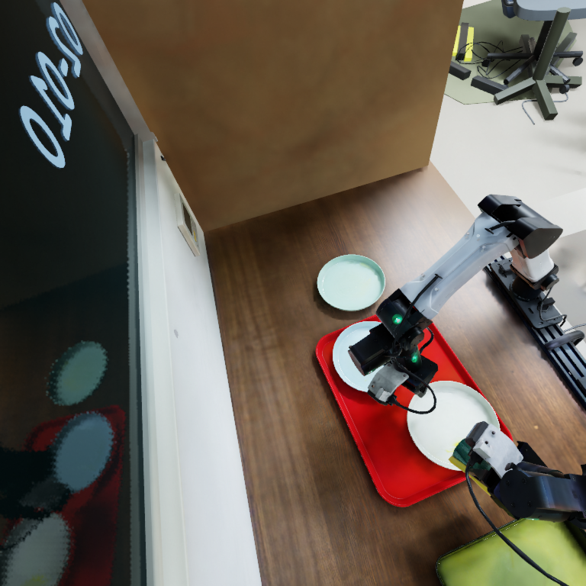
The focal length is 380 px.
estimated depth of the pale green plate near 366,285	41 inches
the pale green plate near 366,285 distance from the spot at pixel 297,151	17 inches
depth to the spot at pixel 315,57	35 inches
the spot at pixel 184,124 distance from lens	37 inches
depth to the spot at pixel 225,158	41 inches
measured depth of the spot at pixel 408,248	43 inches
